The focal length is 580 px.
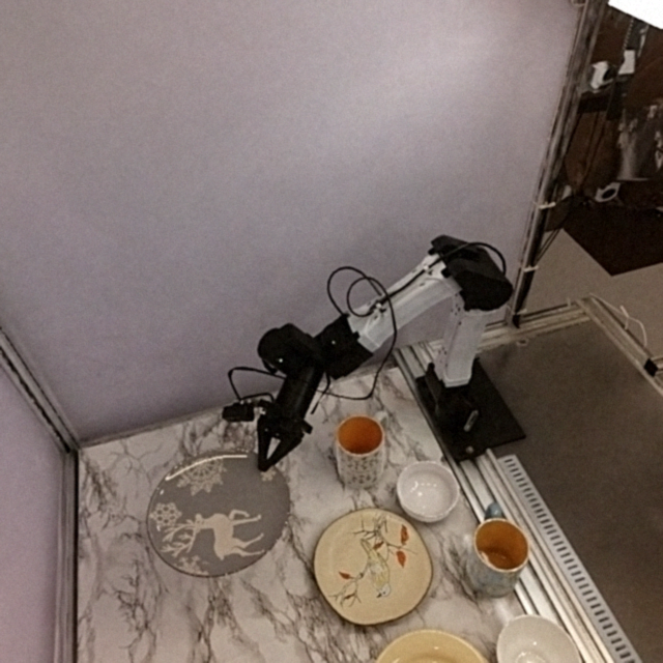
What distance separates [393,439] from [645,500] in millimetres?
473

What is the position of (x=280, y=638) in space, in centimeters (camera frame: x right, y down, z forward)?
(-8.2, 49.0, 92.1)

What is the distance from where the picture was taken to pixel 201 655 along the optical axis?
2.984 feet

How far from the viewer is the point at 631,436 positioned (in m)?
1.15

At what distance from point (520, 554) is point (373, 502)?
272 mm

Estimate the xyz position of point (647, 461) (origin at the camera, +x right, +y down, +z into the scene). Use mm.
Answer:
(609, 250, 1111)

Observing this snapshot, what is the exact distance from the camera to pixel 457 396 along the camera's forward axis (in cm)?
107.3

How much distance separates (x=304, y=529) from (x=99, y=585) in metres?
0.36

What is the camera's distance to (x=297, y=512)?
3.511ft

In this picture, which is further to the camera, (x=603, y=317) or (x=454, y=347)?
(x=603, y=317)

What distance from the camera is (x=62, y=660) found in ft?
3.06

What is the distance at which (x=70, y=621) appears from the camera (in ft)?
3.17

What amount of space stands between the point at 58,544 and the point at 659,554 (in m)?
1.06

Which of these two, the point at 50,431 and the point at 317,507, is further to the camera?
the point at 50,431

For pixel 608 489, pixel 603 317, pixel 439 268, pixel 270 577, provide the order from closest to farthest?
1. pixel 439 268
2. pixel 270 577
3. pixel 608 489
4. pixel 603 317

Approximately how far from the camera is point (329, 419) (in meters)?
1.21

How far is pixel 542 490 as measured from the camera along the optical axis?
42.52 inches
